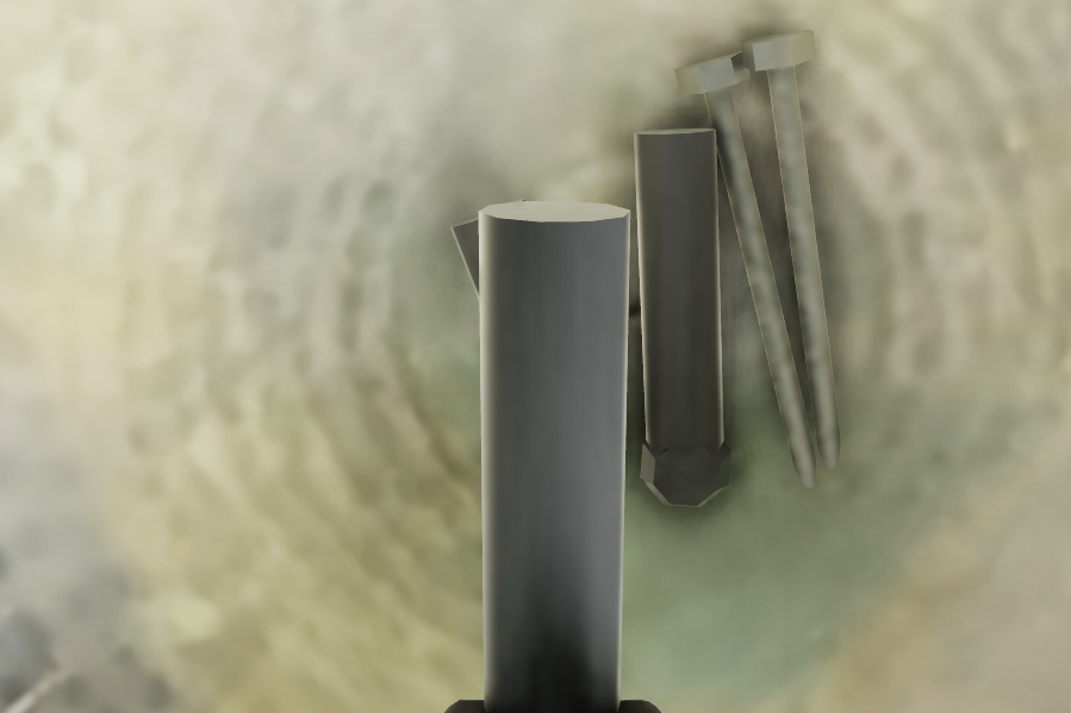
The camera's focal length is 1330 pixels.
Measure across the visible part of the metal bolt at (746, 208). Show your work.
Actual size ~ 9.1 cm
Opposite edges: (709, 59), (814, 481)
Size in the image = sqrt((814 - 709)**2 + (481 - 59)**2) = 435 px
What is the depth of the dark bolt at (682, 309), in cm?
26.5
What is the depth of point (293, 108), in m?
0.248
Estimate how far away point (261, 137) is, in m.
0.248
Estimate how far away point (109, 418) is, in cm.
25.3
